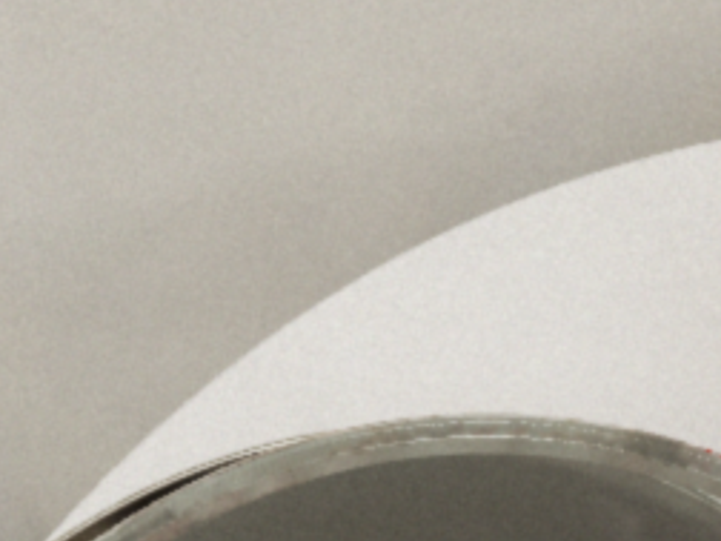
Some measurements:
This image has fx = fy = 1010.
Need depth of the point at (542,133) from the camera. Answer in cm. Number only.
73
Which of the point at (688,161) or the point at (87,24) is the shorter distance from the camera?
point at (688,161)
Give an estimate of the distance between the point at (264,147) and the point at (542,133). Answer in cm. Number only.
20
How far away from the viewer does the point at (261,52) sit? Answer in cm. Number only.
67
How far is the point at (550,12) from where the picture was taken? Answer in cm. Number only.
67
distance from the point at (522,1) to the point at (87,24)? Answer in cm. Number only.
27
